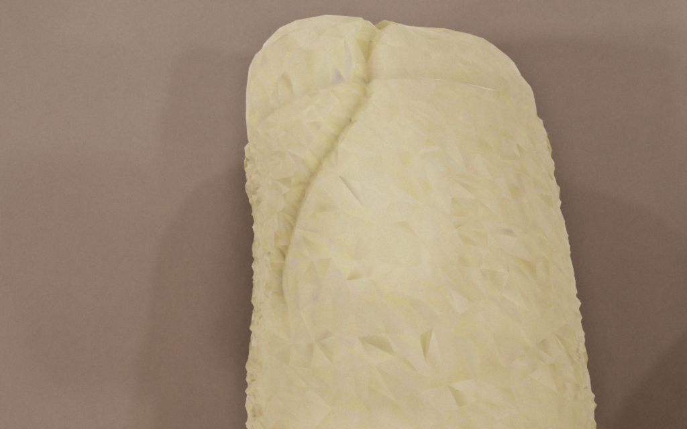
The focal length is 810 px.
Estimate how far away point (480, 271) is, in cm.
16.2
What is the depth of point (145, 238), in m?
0.250
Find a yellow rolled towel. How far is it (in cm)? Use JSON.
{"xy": [407, 133], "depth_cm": 17.0}
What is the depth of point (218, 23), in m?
0.272
